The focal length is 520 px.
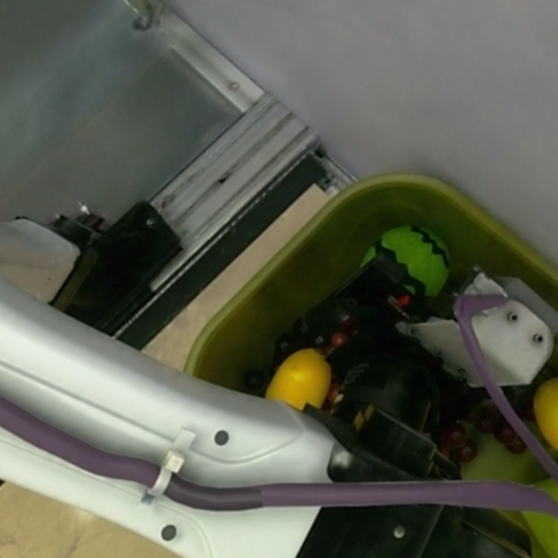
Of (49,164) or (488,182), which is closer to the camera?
(488,182)

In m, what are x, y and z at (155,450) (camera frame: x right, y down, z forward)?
(-0.040, 0.056, 0.180)

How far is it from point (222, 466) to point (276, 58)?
0.43m

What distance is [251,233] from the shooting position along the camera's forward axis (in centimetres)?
61.5

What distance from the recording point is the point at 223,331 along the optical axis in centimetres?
42.4

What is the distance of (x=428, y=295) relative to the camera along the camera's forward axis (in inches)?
17.33

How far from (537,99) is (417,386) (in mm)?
183

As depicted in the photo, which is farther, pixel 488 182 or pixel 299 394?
pixel 299 394

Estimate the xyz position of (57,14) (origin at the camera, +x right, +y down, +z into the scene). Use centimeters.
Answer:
(-30.8, -37.0, 72.0)

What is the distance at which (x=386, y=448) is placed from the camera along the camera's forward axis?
0.22 m

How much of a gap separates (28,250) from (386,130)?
28.2cm

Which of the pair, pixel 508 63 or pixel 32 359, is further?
pixel 508 63

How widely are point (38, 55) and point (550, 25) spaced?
0.71 metres

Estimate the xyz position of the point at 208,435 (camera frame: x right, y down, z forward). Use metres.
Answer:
(-0.024, 0.053, 0.186)

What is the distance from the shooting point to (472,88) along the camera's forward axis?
0.27 metres

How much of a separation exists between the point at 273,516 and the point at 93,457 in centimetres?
6.7

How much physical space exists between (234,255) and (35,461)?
450 millimetres

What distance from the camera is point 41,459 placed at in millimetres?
173

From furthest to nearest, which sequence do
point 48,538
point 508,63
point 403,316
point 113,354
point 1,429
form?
point 48,538, point 403,316, point 508,63, point 113,354, point 1,429

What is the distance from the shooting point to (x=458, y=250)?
1.492ft

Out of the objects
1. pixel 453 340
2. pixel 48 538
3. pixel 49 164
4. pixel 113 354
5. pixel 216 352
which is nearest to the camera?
pixel 113 354

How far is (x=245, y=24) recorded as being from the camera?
0.50 m

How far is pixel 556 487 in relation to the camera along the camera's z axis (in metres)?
0.42
